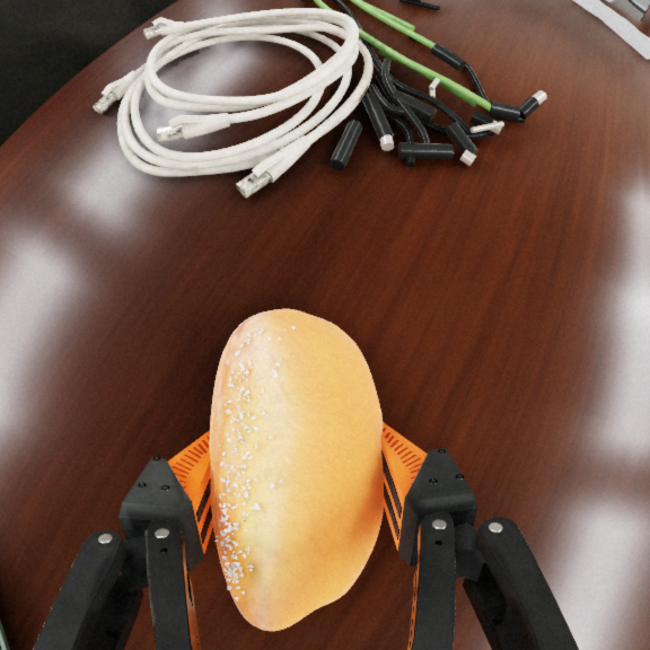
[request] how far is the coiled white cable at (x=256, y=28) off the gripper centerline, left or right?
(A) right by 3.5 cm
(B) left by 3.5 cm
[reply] (B)
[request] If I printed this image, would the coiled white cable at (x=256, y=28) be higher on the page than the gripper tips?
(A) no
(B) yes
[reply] (B)
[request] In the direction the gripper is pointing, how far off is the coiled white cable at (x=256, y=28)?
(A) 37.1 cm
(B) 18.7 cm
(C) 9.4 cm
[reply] (B)
